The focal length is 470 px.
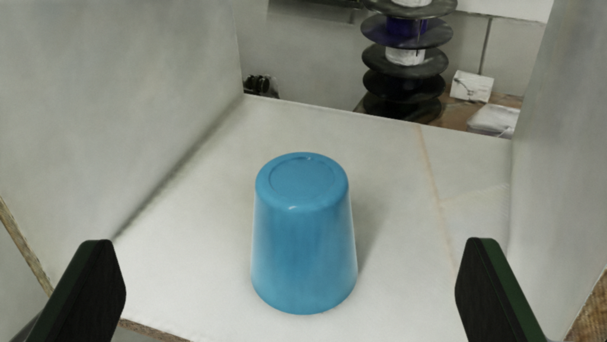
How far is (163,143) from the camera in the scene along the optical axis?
40.6 centimetres

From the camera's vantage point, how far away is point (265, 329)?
11.88 inches

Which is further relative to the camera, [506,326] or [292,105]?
[292,105]

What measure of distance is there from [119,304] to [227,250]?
0.238 m

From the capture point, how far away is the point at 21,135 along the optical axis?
269 millimetres

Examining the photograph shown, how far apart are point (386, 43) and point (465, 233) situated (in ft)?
2.482

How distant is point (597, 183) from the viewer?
0.585 feet

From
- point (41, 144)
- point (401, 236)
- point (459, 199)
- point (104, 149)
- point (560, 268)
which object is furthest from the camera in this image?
point (459, 199)

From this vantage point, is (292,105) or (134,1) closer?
(134,1)

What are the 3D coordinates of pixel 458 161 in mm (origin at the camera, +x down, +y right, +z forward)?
(-8, 142, 433)

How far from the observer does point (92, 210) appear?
33.8cm

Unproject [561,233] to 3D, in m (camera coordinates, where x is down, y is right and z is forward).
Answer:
(0.028, 0.116, 0.213)

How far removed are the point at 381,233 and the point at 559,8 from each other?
0.207 metres

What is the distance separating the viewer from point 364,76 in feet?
3.996

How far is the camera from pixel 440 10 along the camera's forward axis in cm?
100.1

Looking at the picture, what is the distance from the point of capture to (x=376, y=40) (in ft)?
3.466

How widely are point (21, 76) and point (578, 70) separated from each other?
30.0 cm
